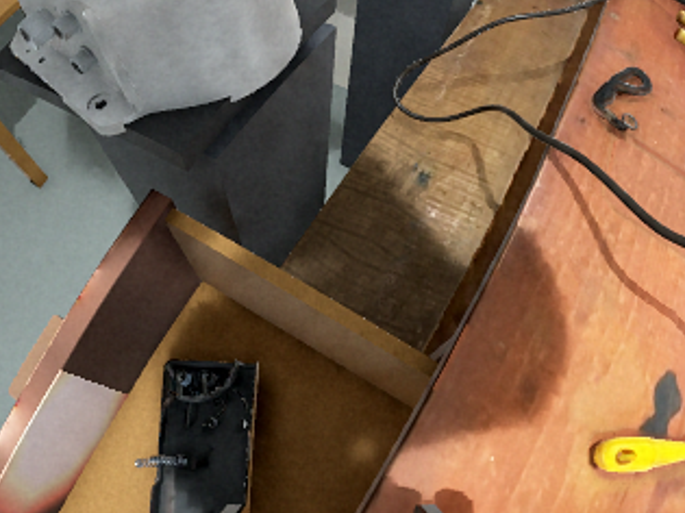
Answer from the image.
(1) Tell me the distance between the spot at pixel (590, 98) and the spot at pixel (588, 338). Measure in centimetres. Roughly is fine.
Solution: 19
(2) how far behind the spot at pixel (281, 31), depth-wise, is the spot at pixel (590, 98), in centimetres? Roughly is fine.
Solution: 5
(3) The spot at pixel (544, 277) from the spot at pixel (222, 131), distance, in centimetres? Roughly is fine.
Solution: 21
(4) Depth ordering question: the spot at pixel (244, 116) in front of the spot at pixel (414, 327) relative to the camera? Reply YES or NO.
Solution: YES
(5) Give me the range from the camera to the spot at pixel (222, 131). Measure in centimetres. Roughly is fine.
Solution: 30
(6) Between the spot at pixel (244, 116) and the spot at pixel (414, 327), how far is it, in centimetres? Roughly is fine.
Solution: 21
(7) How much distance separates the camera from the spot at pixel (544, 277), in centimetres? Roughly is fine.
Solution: 27
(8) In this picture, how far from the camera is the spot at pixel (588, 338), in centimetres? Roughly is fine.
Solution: 26
